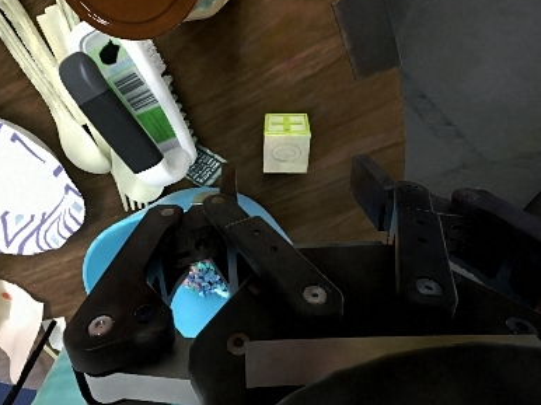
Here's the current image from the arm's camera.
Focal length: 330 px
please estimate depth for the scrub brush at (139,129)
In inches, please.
6.3
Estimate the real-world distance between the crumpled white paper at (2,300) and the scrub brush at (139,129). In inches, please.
13.8
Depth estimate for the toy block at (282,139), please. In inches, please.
7.9
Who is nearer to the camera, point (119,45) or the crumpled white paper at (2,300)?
point (119,45)
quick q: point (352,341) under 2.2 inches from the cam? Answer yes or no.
No
